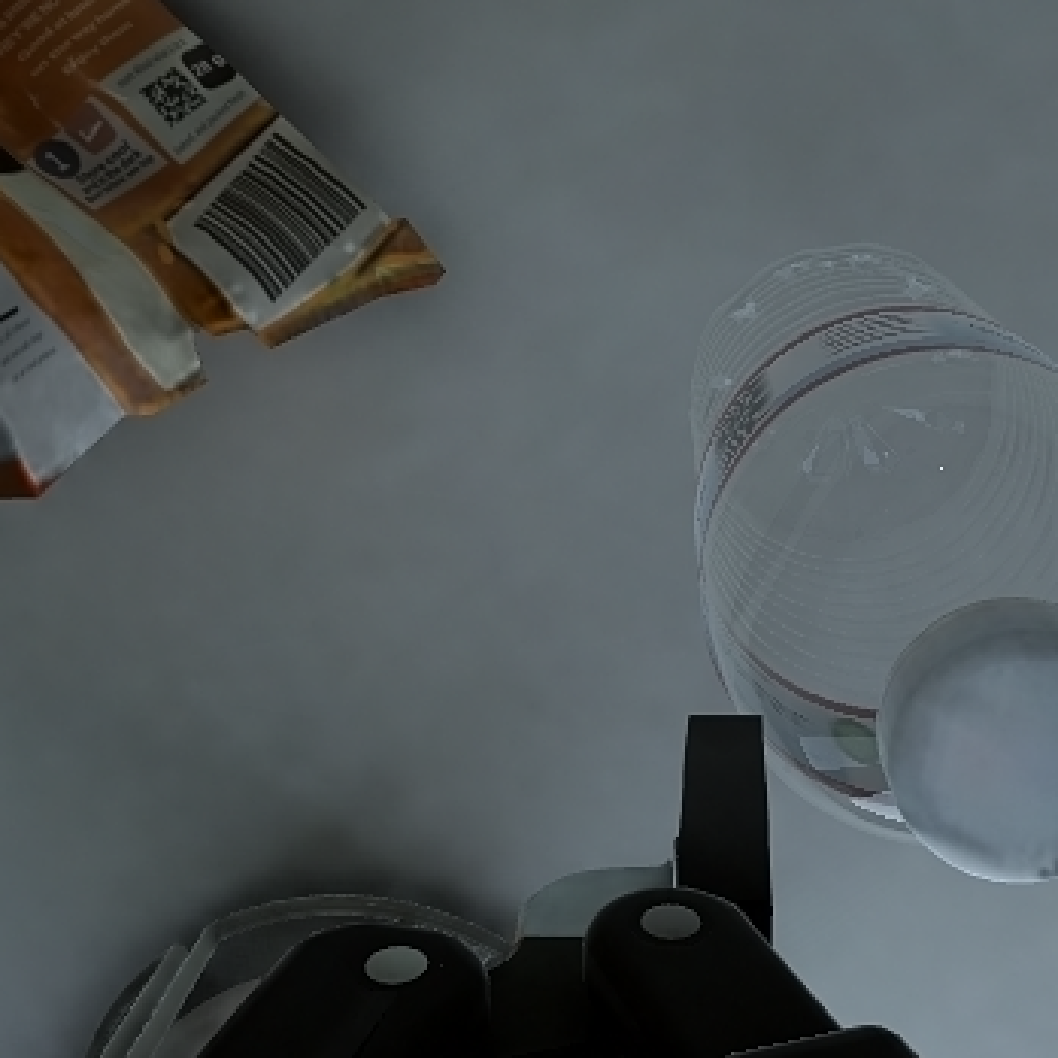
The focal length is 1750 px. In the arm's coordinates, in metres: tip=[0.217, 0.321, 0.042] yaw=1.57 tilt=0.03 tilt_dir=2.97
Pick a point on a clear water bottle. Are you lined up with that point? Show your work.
Clear water bottle: pixel (941, 450)
Where the gripper would land: (1018, 765)
Offset right in the image ≈ -0.005 m
Offset up in the image ≈ 0.025 m
Image right, in the arm's axes = (cos(yaw), sin(yaw)) = (cos(1.57), sin(1.57)) = (0.001, 1.000)
Image up, in the arm's axes = (-sin(yaw), cos(yaw)) = (-1.000, 0.001)
Move = offset right * image right + offset up * image up = -0.005 * (0.001, 1.000) + 0.025 * (-1.000, 0.001) = (-0.025, -0.005) m
Goal = tip + move = (0.217, 0.321) + (-0.025, -0.005) = (0.192, 0.316) m
Length of the move = sqrt((-0.025)^2 + (-0.005)^2) = 0.025 m
Lined up (within 0.02 m)? 0.025 >= 0.02, so no
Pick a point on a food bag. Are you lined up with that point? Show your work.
Food bag: pixel (56, 219)
Where the gripper would land: (1018, 765)
Offset right in the image ≈ -0.145 m
Offset up in the image ≈ 0.040 m
Image right, in the arm's axes = (cos(yaw), sin(yaw)) = (cos(1.57), sin(1.57)) = (0.001, 1.000)
Image up, in the arm's axes = (-sin(yaw), cos(yaw)) = (-1.000, 0.001)
Move = offset right * image right + offset up * image up = -0.145 * (0.001, 1.000) + 0.040 * (-1.000, 0.001) = (-0.040, -0.145) m
Goal = tip + move = (0.217, 0.321) + (-0.040, -0.145) = (0.177, 0.176) m
Length of the move = sqrt((-0.040)^2 + (-0.145)^2) = 0.150 m
Lined up (within 0.02 m)? 0.150 >= 0.02, so no
